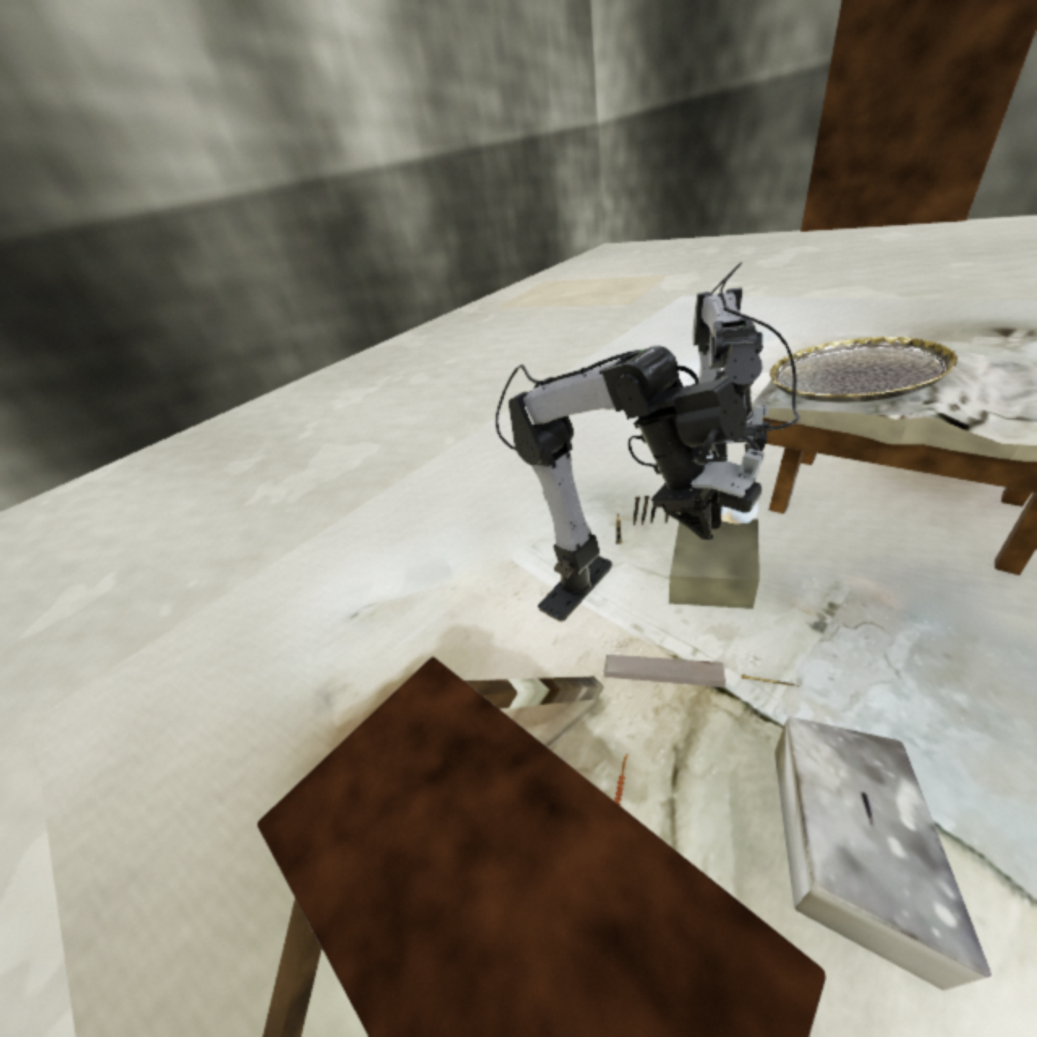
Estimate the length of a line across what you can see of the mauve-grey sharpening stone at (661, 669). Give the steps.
True span ≈ 20.5 cm
Endpoints: (604, 666), (724, 674)
Span in the image = √((724 − 604)² + (674 − 666)²) = 120 px
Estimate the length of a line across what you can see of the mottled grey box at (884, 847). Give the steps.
True span ≈ 17.6 cm
Endpoints: (790, 884), (936, 828)
Span in the image = √((936 − 790)² + (884 − 828)²) = 156 px
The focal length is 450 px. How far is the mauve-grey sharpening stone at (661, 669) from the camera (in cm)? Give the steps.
Depth = focal length × true span / span in the image = 450 × 20.5 / 120 = 76.9 cm
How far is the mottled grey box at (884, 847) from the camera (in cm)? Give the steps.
Depth = focal length × true span / span in the image = 450 × 17.6 / 156 = 50.8 cm
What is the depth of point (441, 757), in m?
0.512
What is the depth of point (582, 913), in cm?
38.6
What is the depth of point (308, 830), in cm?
47.7
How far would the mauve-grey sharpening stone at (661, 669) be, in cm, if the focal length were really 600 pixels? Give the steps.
Depth = focal length × true span / span in the image = 600 × 20.5 / 120 = 102.5 cm
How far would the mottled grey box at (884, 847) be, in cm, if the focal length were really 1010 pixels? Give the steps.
Depth = focal length × true span / span in the image = 1010 × 17.6 / 156 = 113.9 cm
